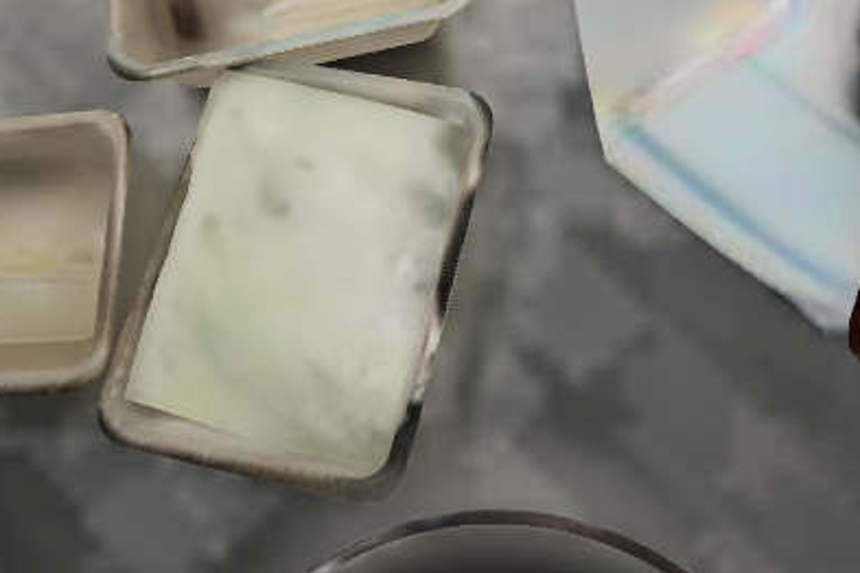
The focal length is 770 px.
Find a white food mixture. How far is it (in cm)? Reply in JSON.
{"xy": [305, 270], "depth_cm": 32.1}
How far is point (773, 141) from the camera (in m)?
0.38
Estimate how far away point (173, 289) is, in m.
0.33
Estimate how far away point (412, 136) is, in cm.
34.4
